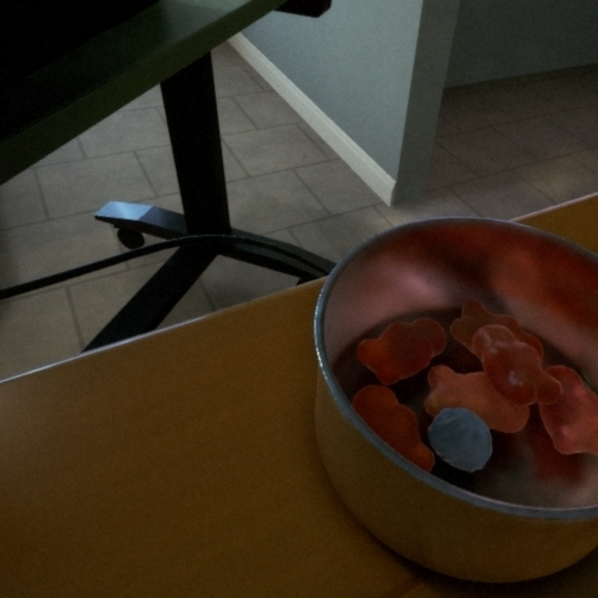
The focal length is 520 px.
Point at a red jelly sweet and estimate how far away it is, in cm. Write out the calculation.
Position in the image: (505, 353)
Edge pixels: (483, 327), (541, 403)
Size in the image = √((541 − 483)² + (403 − 327)²) = 96 px
Real size ≈ 2.1 cm
Distance from the camera = focal length × real size ÷ size in the image = 520 × 2.1 ÷ 96 = 11.4 cm
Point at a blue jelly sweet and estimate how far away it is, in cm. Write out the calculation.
Position in the image: (469, 432)
Edge pixels: (433, 420), (489, 457)
Size in the image = √((489 − 433)² + (457 − 420)²) = 67 px
Real size ≈ 1.3 cm
Distance from the camera = focal length × real size ÷ size in the image = 520 × 1.3 ÷ 67 = 10.1 cm
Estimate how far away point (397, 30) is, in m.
1.430
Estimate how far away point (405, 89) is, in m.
1.480
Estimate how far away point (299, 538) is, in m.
0.100
